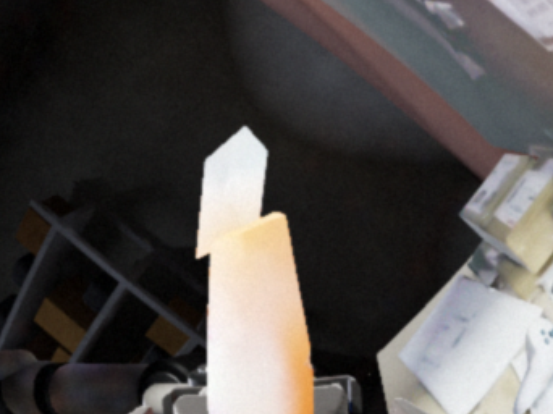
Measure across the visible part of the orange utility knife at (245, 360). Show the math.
Real span: about 3.0 cm
Opposite edges: (207, 362), (308, 357)
Apparent span = sqrt((308 - 207)^2 + (362 - 357)^2) = 101 px
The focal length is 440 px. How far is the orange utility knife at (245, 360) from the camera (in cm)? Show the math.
Distance from the camera = focal length * real span / apparent span = 440 * 3.0 / 101 = 13.1 cm
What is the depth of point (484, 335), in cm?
63.3
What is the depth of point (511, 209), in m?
0.609
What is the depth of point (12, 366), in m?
0.416
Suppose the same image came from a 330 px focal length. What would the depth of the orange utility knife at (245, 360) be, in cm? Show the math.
Distance from the camera = focal length * real span / apparent span = 330 * 3.0 / 101 = 9.8 cm
